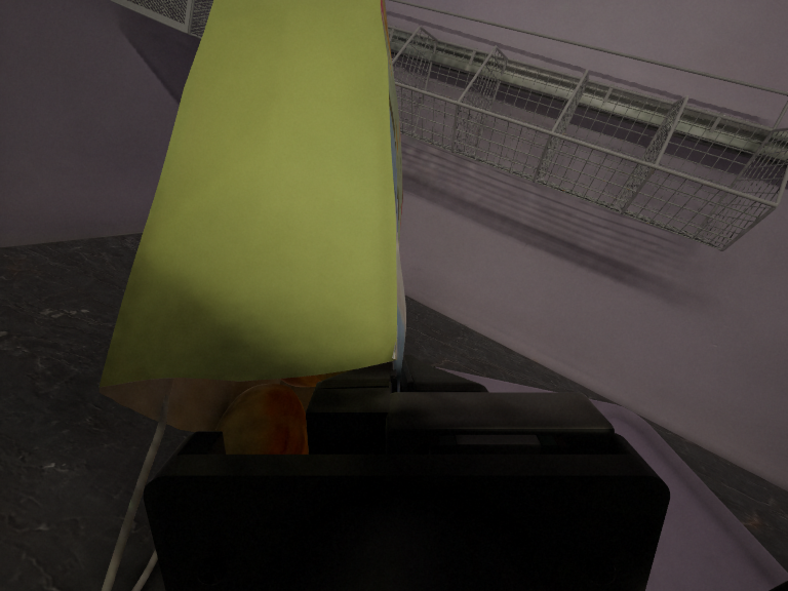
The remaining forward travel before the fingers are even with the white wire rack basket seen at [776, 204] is 190 millimeters.
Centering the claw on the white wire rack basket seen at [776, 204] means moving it 343 millimeters to the right and 66 millimeters up.
